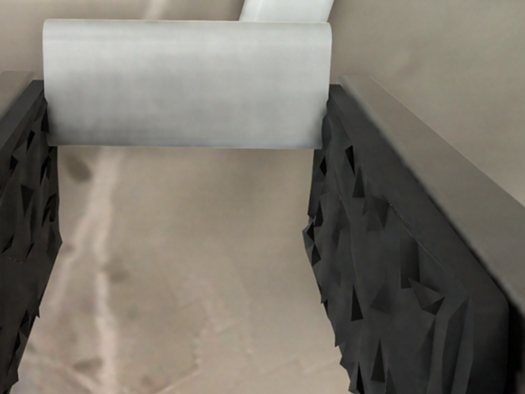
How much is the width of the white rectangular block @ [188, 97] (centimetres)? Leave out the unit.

1.4

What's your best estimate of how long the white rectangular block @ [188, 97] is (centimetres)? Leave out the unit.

3.2

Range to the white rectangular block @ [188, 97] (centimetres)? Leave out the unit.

8.4

